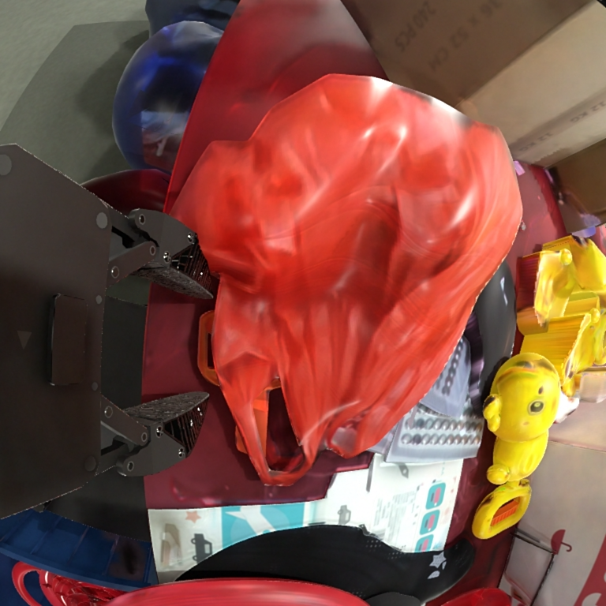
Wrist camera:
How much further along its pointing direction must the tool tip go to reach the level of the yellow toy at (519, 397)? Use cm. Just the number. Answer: 7.5
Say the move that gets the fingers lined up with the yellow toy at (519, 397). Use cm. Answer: 26.3 to the right / 5.6 down
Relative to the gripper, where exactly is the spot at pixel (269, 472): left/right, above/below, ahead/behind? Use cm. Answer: 4.1 to the right / 9.0 down / 0.9 forward
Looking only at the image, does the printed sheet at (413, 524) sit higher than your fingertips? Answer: no
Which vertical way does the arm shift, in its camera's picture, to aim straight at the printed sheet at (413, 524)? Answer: down
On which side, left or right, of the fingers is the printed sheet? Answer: right
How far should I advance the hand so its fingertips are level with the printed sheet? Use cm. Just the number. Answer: 8.6
